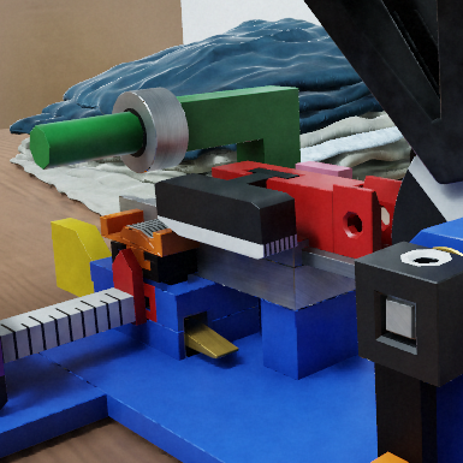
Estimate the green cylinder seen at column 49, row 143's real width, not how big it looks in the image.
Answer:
approximately 0.6 inches
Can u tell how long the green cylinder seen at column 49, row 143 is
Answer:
approximately 1.5 inches
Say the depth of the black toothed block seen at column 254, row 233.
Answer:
approximately 10.5 inches
